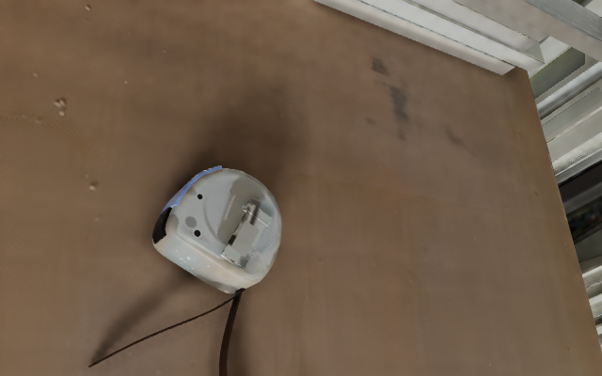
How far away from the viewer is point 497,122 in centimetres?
65.8

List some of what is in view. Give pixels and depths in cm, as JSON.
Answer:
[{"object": "white profile", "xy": [371, 13], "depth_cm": 57.7}]

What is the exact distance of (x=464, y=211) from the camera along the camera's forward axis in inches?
22.07

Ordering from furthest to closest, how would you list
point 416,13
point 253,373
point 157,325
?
point 416,13
point 253,373
point 157,325

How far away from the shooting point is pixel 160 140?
15.69 inches

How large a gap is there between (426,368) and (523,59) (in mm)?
402

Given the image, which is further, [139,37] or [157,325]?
[139,37]

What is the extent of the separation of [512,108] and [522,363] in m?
0.306

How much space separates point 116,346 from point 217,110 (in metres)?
0.188

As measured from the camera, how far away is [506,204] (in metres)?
0.606

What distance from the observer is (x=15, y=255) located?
0.318m

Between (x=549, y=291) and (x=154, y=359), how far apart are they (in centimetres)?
42.1

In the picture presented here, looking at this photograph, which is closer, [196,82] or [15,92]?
[15,92]

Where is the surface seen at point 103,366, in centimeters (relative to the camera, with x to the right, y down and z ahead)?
(-10.9, 9.9, 32.2)

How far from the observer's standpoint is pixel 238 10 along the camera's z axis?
490 mm

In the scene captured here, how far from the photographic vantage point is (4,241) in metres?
0.318

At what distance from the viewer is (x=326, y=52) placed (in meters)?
0.535

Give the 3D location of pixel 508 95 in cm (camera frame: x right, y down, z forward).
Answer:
(24.9, -11.1, 69.7)
